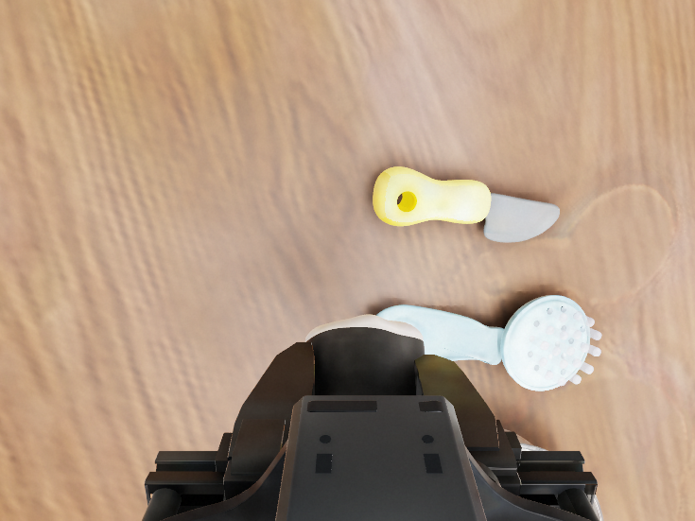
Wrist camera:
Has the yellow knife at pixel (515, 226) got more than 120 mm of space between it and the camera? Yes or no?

yes

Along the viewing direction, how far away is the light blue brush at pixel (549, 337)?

231 mm

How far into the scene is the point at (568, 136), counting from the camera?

232 mm

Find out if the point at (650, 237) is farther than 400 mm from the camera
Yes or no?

no

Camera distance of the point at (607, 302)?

248 mm

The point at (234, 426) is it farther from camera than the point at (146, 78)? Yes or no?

no

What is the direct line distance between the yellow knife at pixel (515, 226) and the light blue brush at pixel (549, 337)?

49 mm

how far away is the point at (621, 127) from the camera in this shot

234 mm

